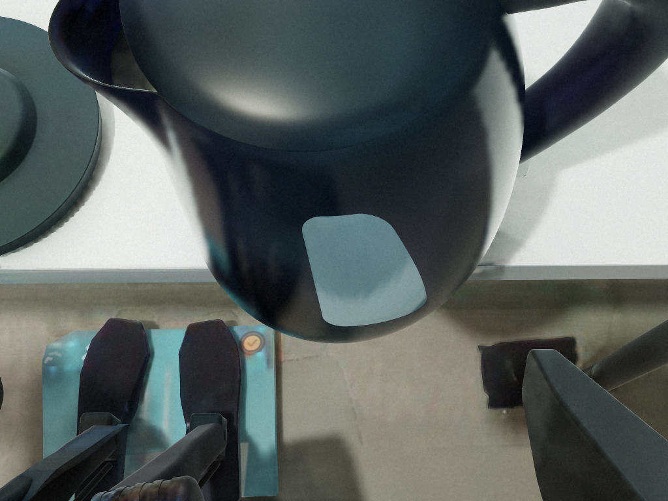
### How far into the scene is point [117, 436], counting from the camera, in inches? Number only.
39.3

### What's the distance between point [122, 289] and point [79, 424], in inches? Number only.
9.1

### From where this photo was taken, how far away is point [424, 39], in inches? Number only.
8.3

